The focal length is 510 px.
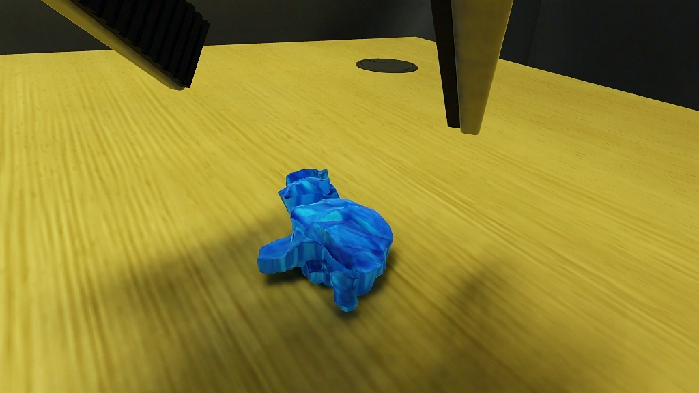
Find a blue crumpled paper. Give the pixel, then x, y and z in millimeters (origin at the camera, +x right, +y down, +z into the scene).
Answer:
(324,244), at (-8, 15, 159)

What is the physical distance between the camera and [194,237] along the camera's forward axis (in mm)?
188

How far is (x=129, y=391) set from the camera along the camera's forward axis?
0.12m

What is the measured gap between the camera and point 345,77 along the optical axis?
43.3 centimetres

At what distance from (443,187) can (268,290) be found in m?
0.11

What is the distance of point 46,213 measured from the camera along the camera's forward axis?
0.20 metres

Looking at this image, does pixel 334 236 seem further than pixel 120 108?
No

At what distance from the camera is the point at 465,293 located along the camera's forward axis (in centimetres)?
16.4

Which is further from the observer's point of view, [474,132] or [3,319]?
[3,319]

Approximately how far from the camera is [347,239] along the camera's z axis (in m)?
0.16

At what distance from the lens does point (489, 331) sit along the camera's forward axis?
0.487 feet

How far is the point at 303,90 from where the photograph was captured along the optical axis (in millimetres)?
387

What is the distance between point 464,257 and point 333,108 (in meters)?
0.19

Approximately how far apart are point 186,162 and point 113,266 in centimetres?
9.2

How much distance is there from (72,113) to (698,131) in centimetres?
40.4

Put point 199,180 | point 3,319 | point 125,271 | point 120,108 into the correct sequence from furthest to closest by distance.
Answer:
1. point 120,108
2. point 199,180
3. point 125,271
4. point 3,319

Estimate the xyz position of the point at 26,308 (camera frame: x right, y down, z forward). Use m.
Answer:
(-0.094, 0.032, 0.148)

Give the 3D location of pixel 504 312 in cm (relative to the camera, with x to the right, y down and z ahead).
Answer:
(4.8, 3.6, 15.7)
